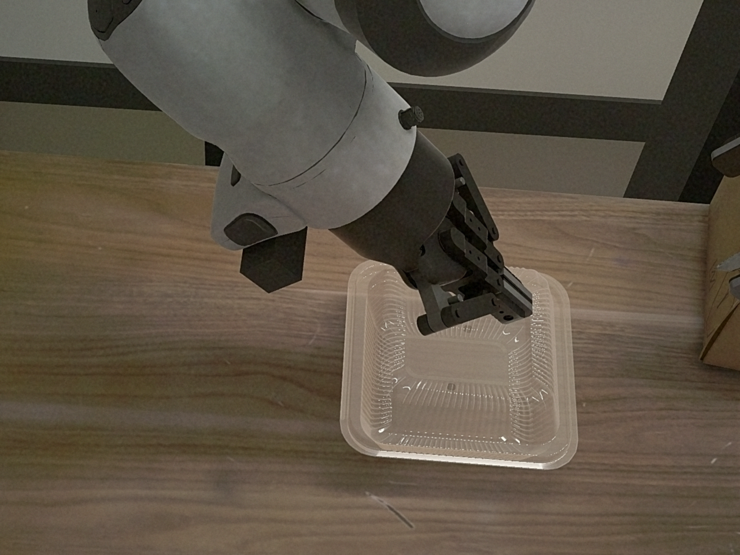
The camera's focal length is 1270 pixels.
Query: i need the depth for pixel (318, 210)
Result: 26.3 in
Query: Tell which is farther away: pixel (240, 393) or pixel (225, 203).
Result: pixel (240, 393)
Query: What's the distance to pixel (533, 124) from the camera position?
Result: 85.1 in
